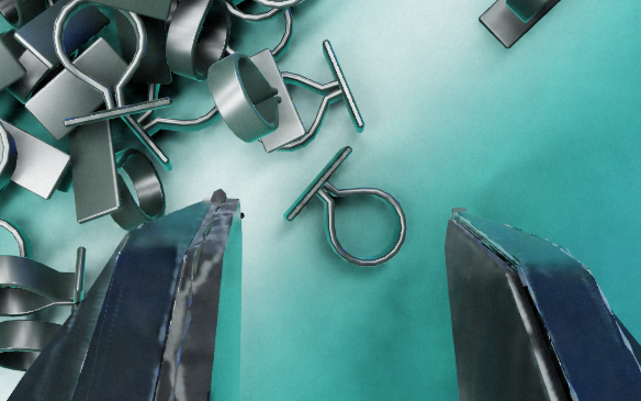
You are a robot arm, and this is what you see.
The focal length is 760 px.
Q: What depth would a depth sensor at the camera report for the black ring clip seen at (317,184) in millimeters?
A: 117 millimeters
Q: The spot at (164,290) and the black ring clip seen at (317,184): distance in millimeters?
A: 52 millimeters
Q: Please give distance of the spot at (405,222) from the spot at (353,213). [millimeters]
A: 9 millimeters
